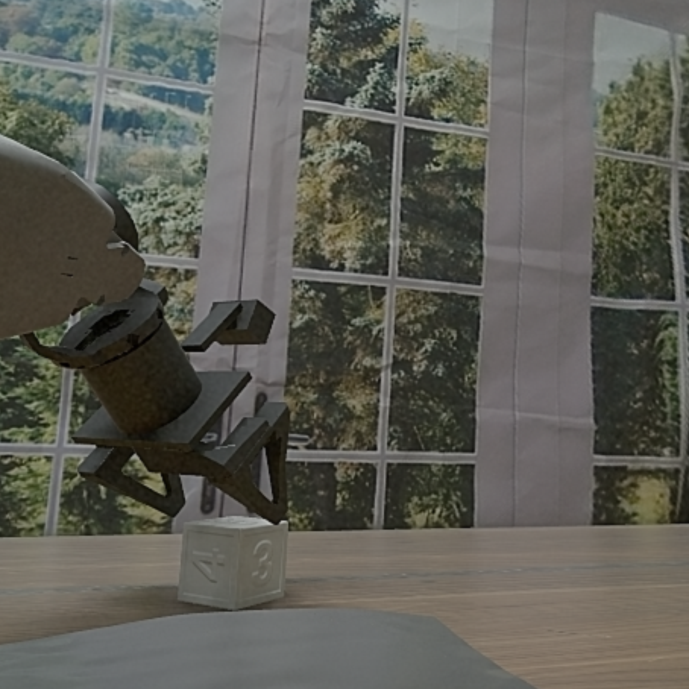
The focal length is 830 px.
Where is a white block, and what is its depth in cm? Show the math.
Position in the image: (254, 575)
Endpoints: (180, 558), (285, 567)
Size in pixels = sqrt((285 - 180)^2 + (567 - 558)^2) = 105 px
Real size: about 7.0 cm
Distance = focal length * real size / size in pixels = 830 * 7.0 / 105 = 55.3 cm
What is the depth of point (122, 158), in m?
0.901
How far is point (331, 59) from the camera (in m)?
1.003
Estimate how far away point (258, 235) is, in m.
0.934
